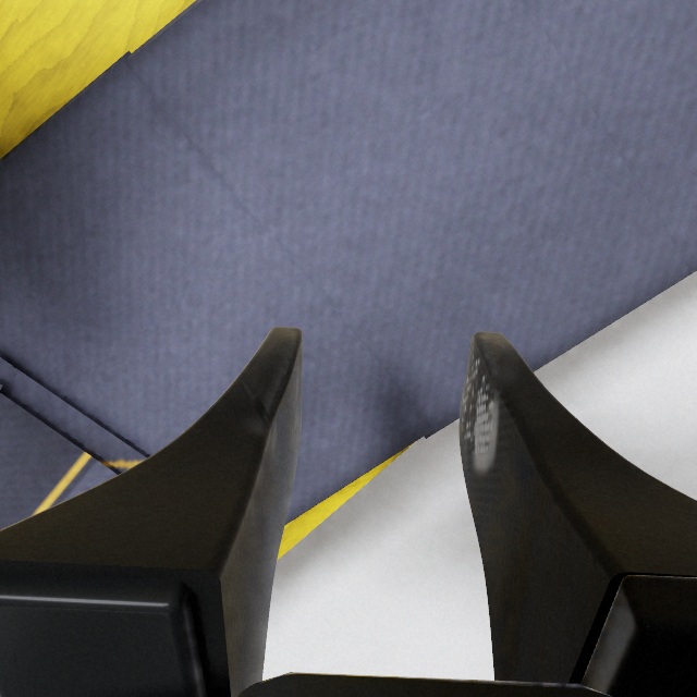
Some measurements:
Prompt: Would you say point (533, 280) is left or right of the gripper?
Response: It's right for point (533, 280).

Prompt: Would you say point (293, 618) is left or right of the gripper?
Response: It's left for point (293, 618).

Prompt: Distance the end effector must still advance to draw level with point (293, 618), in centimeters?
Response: Something like 9.9 cm.

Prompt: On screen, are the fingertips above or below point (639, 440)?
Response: The fingertips appear above point (639, 440) in the image.

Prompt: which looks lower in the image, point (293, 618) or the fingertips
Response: Point (293, 618) is lower in the image.

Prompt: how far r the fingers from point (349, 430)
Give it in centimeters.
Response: 6.5 cm.

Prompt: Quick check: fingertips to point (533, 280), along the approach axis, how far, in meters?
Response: Something like 0.047 m.

